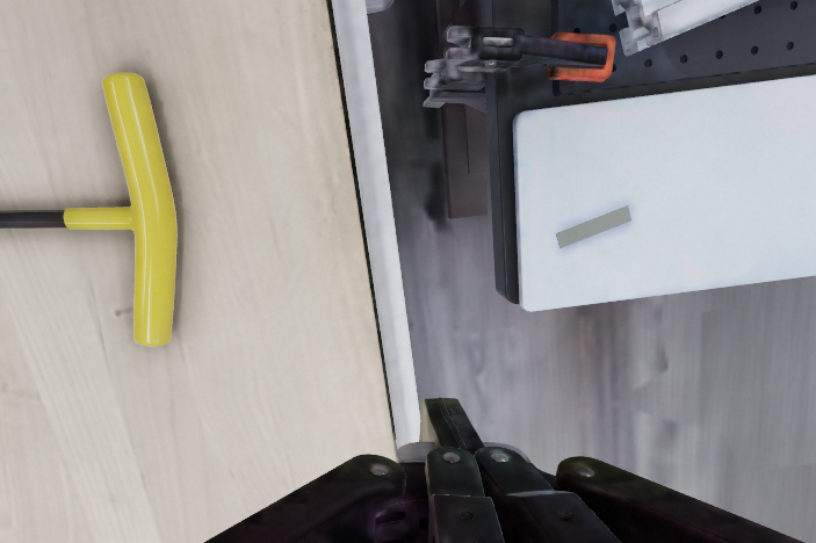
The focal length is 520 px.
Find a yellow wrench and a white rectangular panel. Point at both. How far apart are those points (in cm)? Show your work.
Yellow wrench: at (154, 261), depth ≈ 25.3 cm
White rectangular panel: at (748, 171), depth ≈ 39.1 cm
Difference in the image plane ≈ 40.4 cm
Depth difference = 39.1 - 25.3 = 13.8 cm
Total distance = √(difference in the image plane² + depth difference²) = √(40.4² + 13.8²) = 42.7 cm
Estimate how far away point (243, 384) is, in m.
0.292
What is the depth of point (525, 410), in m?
1.236
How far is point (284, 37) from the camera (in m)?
0.246
